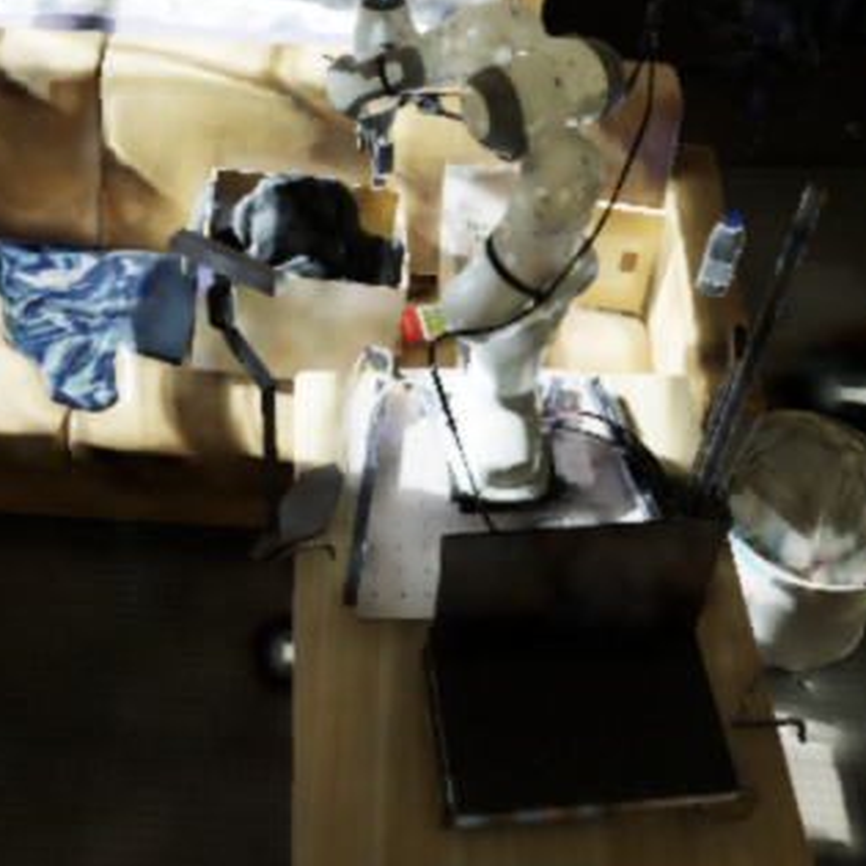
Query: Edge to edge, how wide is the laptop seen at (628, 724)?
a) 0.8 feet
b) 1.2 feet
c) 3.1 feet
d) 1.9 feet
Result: b) 1.2 feet
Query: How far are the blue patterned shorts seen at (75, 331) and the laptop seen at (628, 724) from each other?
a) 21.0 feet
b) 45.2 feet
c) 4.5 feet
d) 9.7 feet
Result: c) 4.5 feet
